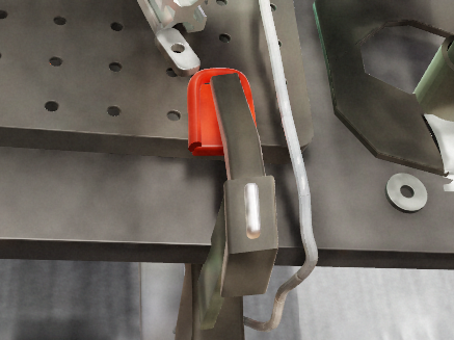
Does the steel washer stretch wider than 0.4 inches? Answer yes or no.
Yes.

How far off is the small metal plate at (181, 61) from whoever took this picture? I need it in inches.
~12.7 inches.

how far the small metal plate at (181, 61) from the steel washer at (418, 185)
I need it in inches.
~4.8 inches.

